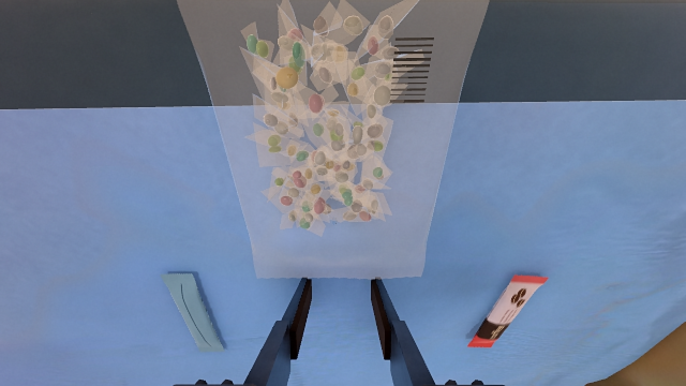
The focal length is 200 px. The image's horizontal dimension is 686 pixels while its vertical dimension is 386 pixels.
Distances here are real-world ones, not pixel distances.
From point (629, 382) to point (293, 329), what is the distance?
340mm

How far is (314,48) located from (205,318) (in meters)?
0.19

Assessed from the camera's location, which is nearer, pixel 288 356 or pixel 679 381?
pixel 288 356

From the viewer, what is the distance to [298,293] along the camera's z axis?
12.1 cm

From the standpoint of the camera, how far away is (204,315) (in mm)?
151

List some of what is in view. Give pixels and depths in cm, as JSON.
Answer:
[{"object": "light blue stick sachet", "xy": [195, 306], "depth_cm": 14.5}]

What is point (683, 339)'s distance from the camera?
16.2 centimetres

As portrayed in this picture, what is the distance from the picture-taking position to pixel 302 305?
111mm

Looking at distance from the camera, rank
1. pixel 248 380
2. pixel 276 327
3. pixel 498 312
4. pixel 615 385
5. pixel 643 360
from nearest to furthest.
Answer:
pixel 248 380 → pixel 276 327 → pixel 498 312 → pixel 643 360 → pixel 615 385

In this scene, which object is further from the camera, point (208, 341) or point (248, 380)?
point (208, 341)

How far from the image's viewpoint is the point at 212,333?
6.35 inches

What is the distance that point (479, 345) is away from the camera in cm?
18.3

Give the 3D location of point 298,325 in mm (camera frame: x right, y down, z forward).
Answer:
(-22, 65, 97)

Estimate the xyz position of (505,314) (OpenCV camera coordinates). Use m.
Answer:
(0.125, 0.094, 0.153)

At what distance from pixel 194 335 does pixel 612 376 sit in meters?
0.41

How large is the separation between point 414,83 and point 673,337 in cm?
31.2

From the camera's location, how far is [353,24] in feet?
0.23

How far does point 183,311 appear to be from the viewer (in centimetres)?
14.7
